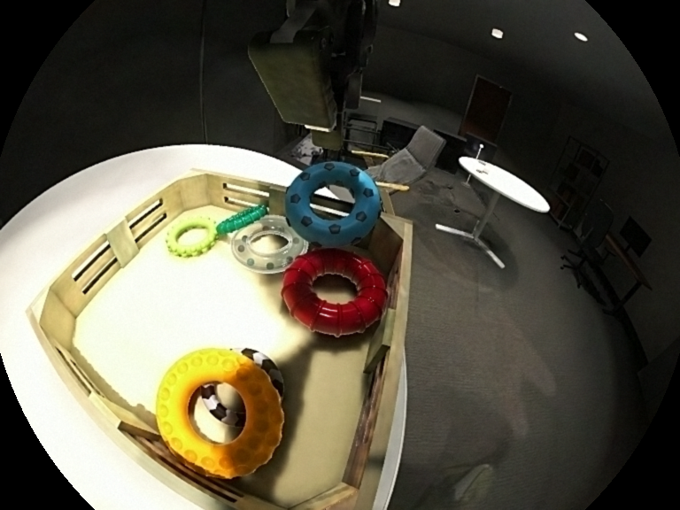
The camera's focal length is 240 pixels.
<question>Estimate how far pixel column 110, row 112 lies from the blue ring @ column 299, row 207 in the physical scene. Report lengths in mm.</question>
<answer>Pixel column 110, row 112 lies at a distance from the blue ring @ column 299, row 207 of about 1323mm.</answer>
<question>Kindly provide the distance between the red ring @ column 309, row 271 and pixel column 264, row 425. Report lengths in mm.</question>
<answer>The estimated distance from pixel column 264, row 425 to the red ring @ column 309, row 271 is 132mm.</answer>
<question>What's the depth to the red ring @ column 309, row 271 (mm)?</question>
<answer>The camera depth at the red ring @ column 309, row 271 is 213mm.</answer>
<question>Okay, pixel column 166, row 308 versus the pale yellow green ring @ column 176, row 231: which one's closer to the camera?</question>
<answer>In this photo, of pixel column 166, row 308 and the pale yellow green ring @ column 176, row 231, the one closer to the camera is pixel column 166, row 308.</answer>
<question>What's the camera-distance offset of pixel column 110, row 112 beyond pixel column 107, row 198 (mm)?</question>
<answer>The range offset of pixel column 110, row 112 beyond pixel column 107, row 198 is 362mm.</answer>
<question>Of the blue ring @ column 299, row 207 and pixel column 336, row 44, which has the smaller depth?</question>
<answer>Weighing the blue ring @ column 299, row 207 against pixel column 336, row 44 for camera distance, the nearer is pixel column 336, row 44.</answer>
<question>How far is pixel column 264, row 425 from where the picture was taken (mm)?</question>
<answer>In camera coordinates, pixel column 264, row 425 has a depth of 110mm.</answer>
